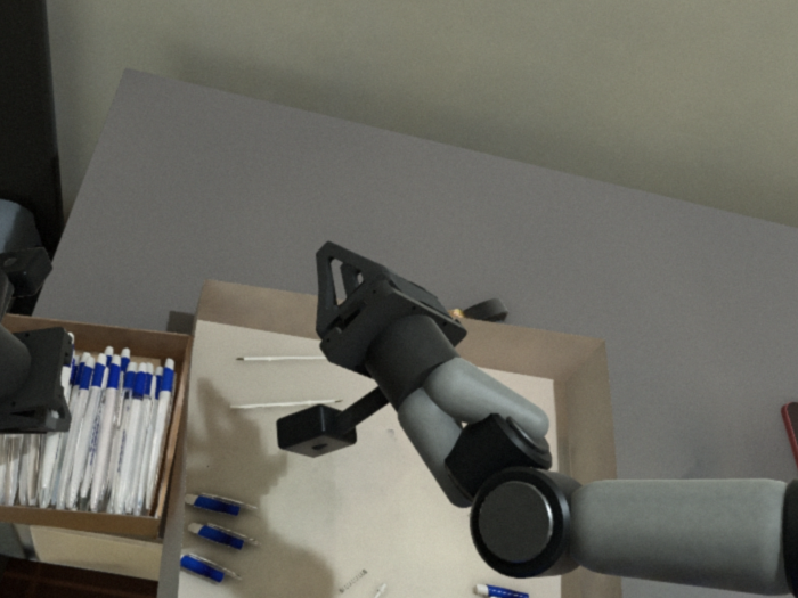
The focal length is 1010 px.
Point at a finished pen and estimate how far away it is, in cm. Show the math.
Location: (100, 464)
Opposite edges: (94, 509), (118, 356)
Size in pixels = √((118 − 94)² + (509 − 356)²) = 155 px
Physical size ≈ 13.6 cm
Depth = focal length × physical size / size in pixels = 1010 × 13.6 / 155 = 88.6 cm
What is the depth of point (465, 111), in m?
1.29
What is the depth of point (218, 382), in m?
0.96
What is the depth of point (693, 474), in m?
1.03
